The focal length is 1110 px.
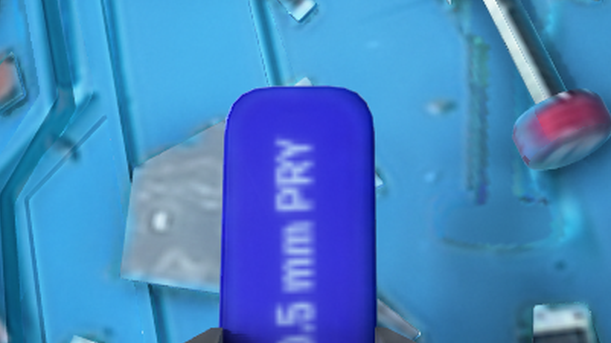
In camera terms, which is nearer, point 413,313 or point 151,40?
point 413,313

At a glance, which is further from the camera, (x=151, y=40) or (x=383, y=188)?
(x=151, y=40)

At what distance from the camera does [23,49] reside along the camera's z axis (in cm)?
27.0

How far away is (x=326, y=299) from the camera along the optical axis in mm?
158

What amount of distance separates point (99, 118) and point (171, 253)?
0.040 meters

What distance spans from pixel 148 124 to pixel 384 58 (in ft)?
0.186

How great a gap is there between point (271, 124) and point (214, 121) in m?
0.094

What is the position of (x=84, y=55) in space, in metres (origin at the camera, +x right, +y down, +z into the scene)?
(-0.053, -0.028, 0.265)

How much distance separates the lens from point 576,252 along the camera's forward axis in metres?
0.225

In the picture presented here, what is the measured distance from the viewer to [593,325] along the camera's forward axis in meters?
0.217

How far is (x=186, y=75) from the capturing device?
25.7cm

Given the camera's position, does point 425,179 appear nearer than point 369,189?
No

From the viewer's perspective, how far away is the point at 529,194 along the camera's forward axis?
230 millimetres

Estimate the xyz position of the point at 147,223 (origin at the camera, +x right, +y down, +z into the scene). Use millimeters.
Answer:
(-35, 11, 243)

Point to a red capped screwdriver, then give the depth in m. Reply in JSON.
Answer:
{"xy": [541, 145], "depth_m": 0.214}

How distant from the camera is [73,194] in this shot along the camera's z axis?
0.256 metres

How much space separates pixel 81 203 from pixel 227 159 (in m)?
0.104

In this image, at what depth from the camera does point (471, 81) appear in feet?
0.786
